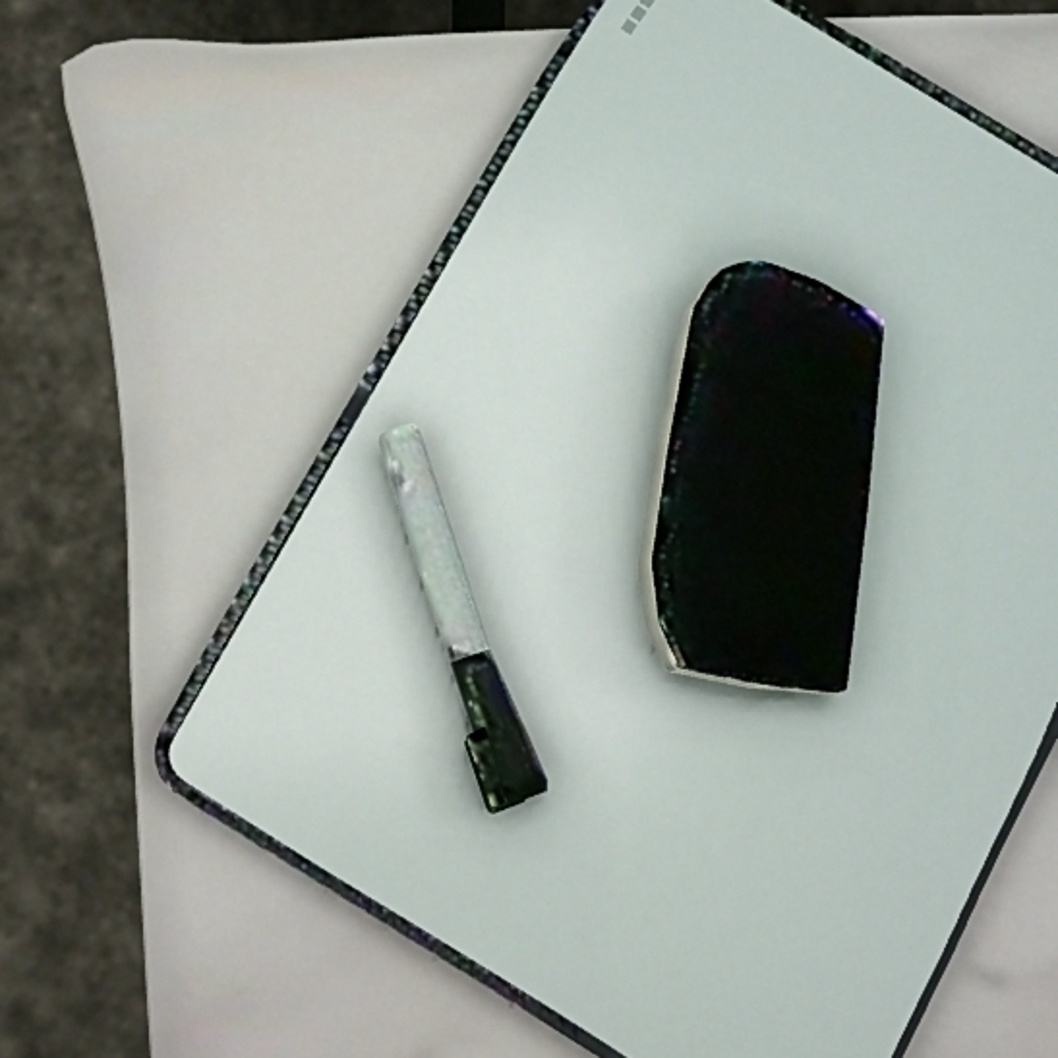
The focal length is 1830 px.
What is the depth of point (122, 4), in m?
1.269
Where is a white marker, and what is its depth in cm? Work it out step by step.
Location: (416, 511)
Edge pixels: (395, 427), (469, 655)
Size in the image = √((469 - 395)² + (655 - 427)²) = 240 px
Physical size ≈ 6.7 cm
Distance = focal length × physical size / size in the image = 1830 × 6.7 / 240 = 51.1 cm
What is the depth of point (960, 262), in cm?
54.1
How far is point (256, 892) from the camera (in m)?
0.512
